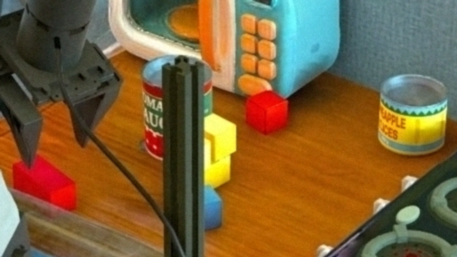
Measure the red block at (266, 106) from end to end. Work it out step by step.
Physical size ≈ 4.6 cm
Edge pixels: (266, 90), (266, 134)
Size in pixels = 134 - 90 = 44 px
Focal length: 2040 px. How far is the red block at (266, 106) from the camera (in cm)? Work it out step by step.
Distance = focal length · physical size / size in pixels = 2040 · 4.6 / 44 = 213.3 cm
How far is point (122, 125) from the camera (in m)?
2.000
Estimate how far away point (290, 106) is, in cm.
204.3
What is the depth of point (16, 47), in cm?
176.3
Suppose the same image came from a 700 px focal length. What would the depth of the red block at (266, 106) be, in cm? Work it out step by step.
Distance = focal length · physical size / size in pixels = 700 · 4.6 / 44 = 73.2 cm
